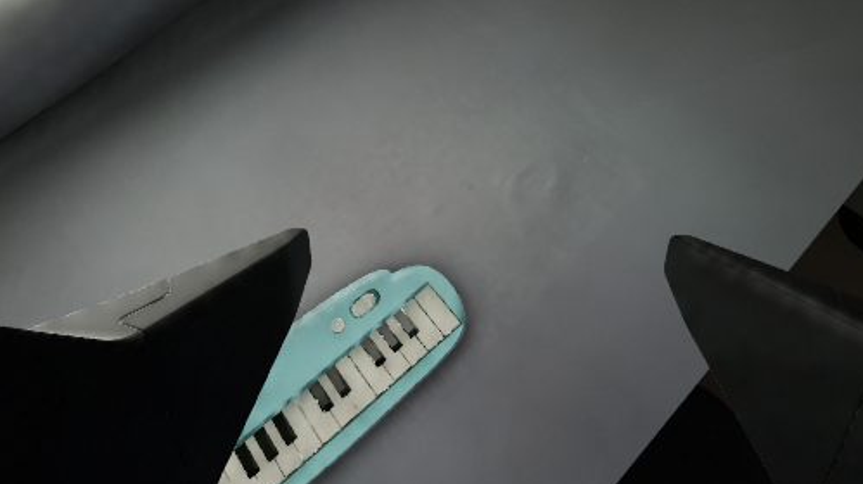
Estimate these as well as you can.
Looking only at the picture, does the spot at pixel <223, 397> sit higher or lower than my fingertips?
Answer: lower
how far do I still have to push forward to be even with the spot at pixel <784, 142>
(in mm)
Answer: 267
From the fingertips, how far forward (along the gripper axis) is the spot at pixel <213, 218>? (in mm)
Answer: 264
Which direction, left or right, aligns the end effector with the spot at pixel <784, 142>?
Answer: right
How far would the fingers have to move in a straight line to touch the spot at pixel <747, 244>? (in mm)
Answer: 317
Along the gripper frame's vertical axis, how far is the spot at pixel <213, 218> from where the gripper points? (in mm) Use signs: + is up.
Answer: -114
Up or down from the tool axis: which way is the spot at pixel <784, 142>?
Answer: down
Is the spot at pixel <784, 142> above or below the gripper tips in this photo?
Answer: above
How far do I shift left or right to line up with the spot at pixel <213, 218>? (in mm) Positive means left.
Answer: 221
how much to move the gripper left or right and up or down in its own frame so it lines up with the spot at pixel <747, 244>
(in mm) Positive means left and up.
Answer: (-211, -109)
